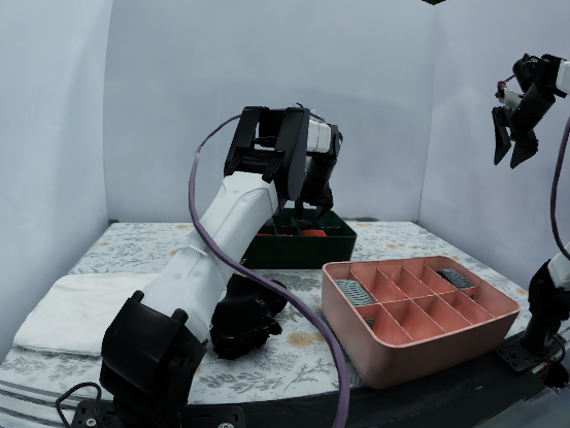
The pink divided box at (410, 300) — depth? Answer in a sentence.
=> Relative to the camera, the pink divided box at (410, 300) sits at a depth of 444 mm.
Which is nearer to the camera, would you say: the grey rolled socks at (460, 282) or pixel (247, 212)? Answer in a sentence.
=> Looking at the grey rolled socks at (460, 282) and pixel (247, 212), what sits nearer the lens is pixel (247, 212).
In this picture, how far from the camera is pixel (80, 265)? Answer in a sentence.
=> The depth at pixel (80, 265) is 583 mm.
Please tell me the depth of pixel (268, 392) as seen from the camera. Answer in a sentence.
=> Along the camera's viewing axis, pixel (268, 392) is 333 mm out.
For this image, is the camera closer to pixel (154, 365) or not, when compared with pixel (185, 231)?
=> yep
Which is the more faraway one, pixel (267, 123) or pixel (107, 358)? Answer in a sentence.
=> Of pixel (267, 123) and pixel (107, 358), the one with the larger depth is pixel (267, 123).
